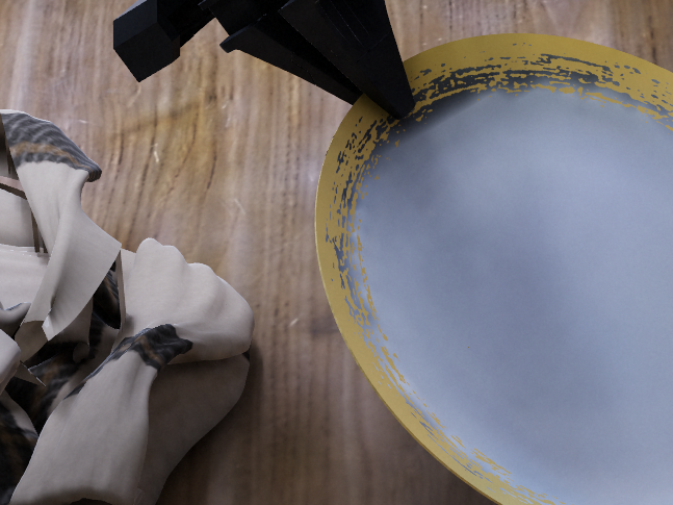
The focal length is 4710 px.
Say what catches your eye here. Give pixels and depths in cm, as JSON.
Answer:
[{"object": "plate", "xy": [633, 311], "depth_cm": 197.8}]

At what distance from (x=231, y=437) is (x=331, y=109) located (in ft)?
0.817

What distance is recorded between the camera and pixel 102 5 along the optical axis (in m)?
2.331

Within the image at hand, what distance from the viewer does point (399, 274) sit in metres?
1.939

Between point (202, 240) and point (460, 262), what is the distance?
244 millimetres

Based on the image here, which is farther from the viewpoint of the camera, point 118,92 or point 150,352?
point 118,92

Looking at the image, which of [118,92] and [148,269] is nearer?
[148,269]

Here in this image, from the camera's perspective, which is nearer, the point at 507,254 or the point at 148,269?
the point at 507,254

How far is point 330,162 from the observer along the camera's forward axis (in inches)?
76.41

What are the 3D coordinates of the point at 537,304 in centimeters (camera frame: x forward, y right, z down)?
(196.0, 8.3, 2.2)

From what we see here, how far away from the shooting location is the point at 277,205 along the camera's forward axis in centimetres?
219.1

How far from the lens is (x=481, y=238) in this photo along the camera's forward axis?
77.48 inches

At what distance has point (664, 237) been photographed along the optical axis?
2.007m

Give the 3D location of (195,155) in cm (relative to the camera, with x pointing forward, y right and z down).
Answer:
(222.6, -6.7, -4.6)

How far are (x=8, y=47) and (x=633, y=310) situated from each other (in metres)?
0.452

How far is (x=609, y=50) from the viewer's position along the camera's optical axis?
80.15 inches

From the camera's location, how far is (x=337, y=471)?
2.034 m

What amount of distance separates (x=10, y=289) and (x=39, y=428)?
2.94 inches
